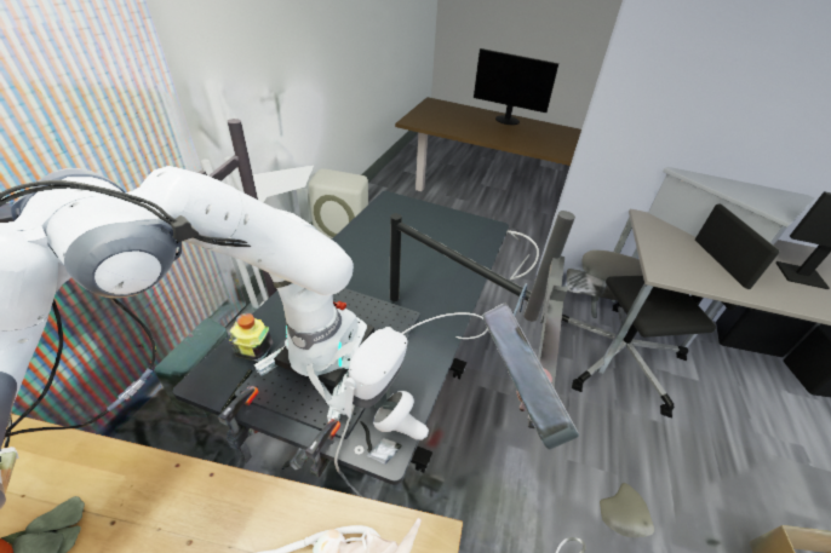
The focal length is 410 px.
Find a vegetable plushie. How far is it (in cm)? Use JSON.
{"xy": [46, 546], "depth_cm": 73.4}
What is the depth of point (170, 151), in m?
1.646
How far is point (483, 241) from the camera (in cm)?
168.0
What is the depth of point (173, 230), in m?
0.557
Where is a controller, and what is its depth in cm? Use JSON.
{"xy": [397, 416], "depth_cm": 86.6}
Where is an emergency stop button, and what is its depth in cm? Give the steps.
Location: (250, 340)
Endpoints: (239, 357), (260, 320)
Size in pixels = √((260 − 239)² + (357 − 320)²) = 43 px
Physical size ≈ 11.4 cm
Depth = focal length × physical size ÷ size in pixels = 410 × 11.4 ÷ 43 = 108.7 cm
